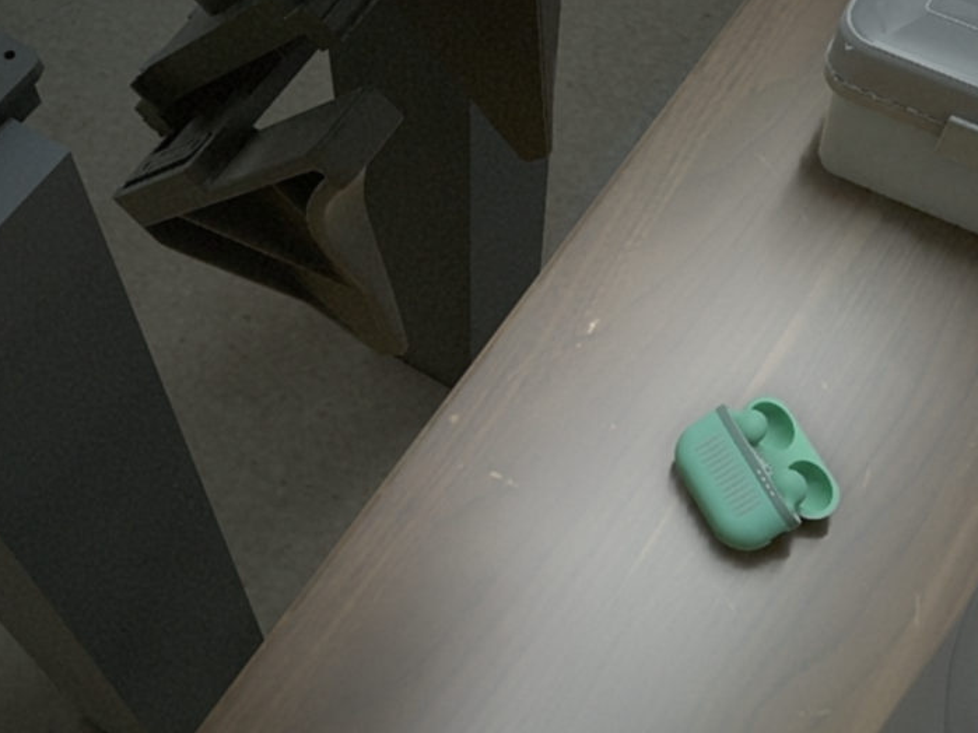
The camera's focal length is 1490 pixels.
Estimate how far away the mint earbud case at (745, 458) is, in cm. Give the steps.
Physical span ≈ 5.8 cm
Opposite edges: (715, 408), (788, 530)
Apparent span = √((788 - 715)² + (530 - 408)²) = 142 px
Depth = focal length · physical span / apparent span = 1490 · 5.8 / 142 = 60.9 cm
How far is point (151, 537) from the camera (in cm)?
104.5
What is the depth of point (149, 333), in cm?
167.6
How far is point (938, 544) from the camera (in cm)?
61.9
